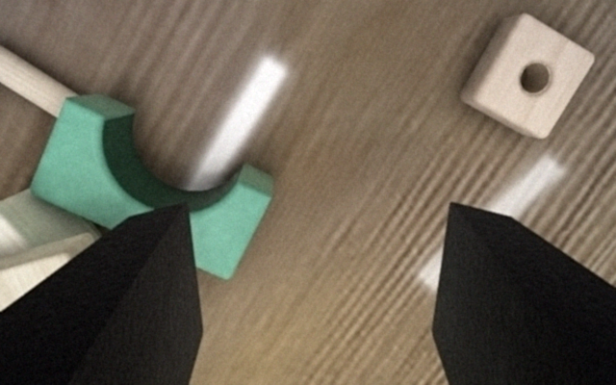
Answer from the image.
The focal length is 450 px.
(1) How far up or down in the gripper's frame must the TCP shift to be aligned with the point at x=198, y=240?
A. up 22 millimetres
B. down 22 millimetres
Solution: B
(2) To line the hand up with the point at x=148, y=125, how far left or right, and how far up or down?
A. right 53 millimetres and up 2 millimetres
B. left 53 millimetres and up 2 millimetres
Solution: B
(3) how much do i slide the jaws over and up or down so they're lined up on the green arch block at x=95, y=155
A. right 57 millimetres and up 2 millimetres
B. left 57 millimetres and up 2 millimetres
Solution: B
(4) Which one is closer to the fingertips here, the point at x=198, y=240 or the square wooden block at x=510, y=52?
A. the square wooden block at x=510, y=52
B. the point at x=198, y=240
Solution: B
